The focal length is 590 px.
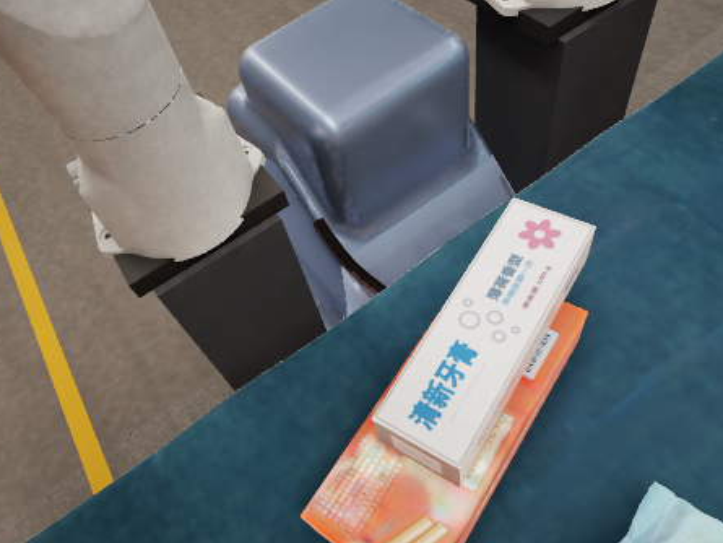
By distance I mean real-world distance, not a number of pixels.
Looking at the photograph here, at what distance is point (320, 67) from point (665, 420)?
46.7 centimetres

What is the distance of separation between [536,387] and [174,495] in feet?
0.90

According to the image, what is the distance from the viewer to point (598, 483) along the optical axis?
400mm

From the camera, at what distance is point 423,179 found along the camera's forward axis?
0.74 m

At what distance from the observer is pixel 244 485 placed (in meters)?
0.43

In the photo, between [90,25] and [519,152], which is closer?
[90,25]

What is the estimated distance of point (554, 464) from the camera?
16.16 inches

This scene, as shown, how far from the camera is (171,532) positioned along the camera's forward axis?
0.42 meters

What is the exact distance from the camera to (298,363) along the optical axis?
48.0 centimetres

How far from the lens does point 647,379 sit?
435 mm

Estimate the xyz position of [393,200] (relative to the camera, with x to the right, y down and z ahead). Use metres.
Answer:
(0.039, -0.086, 0.728)

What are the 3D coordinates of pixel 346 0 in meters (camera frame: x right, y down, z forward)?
(-0.019, -0.322, 0.706)

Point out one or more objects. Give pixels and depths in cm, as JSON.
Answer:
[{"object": "orange-red box", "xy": [384, 508], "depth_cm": 36.7}, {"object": "white toothpaste box", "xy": [507, 304], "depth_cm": 39.0}]

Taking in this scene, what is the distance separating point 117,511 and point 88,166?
275 millimetres

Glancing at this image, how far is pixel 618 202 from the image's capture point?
1.717 feet

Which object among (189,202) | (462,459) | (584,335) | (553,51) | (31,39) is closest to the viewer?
(462,459)

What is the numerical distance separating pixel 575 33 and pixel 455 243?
0.998 ft
